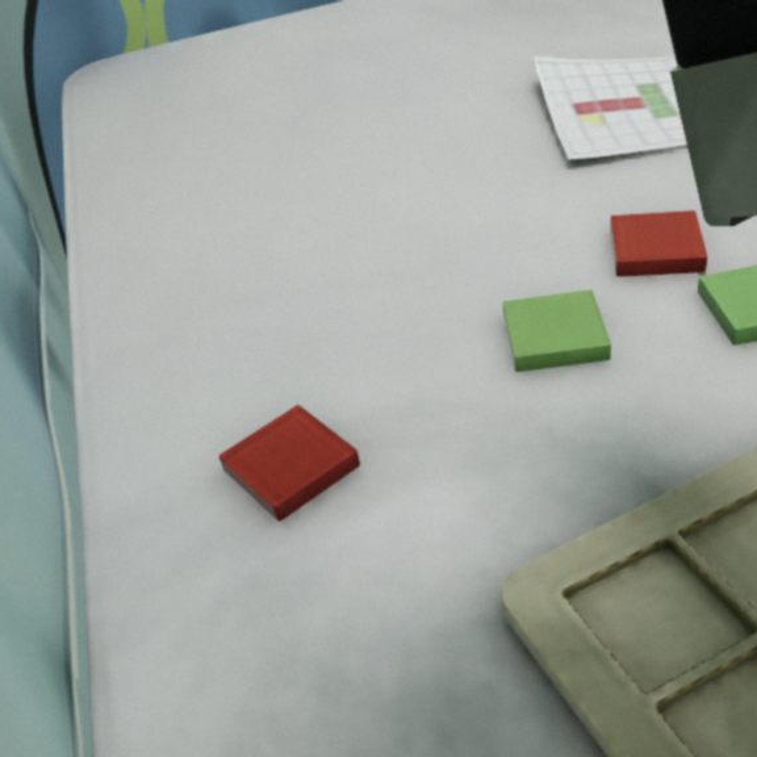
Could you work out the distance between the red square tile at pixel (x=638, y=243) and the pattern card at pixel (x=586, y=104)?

94 millimeters.

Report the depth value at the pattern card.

334 millimeters.

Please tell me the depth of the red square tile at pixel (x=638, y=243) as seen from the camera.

266 millimeters.

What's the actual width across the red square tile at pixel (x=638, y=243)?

25 millimeters.

